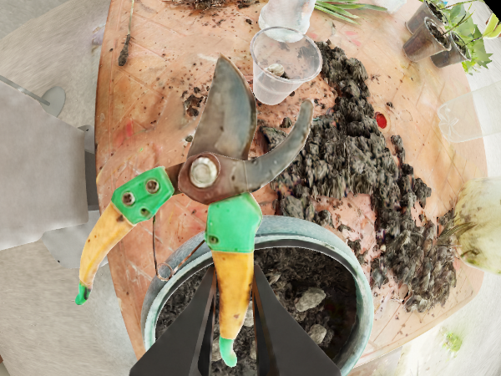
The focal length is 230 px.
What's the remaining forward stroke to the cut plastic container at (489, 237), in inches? 2.3 in
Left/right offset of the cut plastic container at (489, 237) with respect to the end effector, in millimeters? right 428 mm
